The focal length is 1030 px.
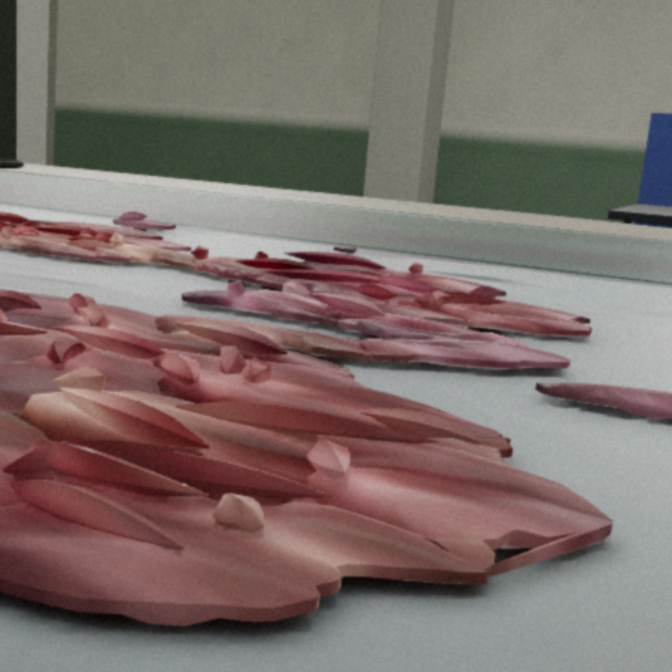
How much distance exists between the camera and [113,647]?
0.079 m

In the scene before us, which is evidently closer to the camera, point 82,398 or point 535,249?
point 82,398

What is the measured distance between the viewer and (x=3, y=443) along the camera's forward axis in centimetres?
11.4

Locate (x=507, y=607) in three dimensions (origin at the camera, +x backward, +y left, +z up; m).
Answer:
(-0.093, -0.015, -0.025)

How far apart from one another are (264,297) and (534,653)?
15.7cm

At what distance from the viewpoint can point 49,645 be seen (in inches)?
3.07

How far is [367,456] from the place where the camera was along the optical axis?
0.122 m

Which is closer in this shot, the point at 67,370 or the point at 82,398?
the point at 82,398

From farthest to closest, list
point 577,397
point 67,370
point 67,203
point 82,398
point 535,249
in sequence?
point 67,203 → point 535,249 → point 577,397 → point 67,370 → point 82,398

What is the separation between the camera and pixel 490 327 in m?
0.237

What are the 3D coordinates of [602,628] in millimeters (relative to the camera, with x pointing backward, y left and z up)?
(-91, -23, -26)

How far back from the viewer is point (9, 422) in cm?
12.4

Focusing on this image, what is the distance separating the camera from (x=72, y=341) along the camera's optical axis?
158mm

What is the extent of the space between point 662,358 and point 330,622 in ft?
0.510

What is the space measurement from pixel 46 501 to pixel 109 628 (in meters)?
0.017

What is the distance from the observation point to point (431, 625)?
0.088 metres

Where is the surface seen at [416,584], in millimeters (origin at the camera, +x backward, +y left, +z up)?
(-96, -8, -23)

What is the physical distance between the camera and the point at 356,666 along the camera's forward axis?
0.080 m

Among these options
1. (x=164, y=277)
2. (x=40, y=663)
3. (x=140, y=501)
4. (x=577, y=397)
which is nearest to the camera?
(x=40, y=663)

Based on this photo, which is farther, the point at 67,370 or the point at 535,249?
the point at 535,249

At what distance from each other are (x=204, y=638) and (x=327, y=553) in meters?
0.016

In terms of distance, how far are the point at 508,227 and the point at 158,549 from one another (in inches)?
28.40

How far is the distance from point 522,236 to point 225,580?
0.646 meters
